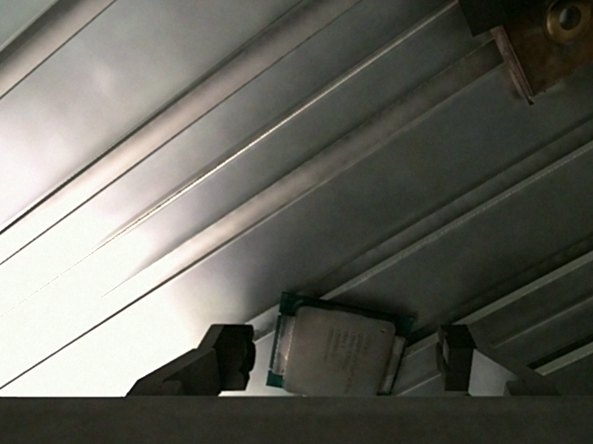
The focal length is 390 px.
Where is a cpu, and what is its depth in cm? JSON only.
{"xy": [364, 338], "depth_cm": 15.4}
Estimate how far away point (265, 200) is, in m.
0.15
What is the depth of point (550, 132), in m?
0.13
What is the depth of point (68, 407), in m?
0.09
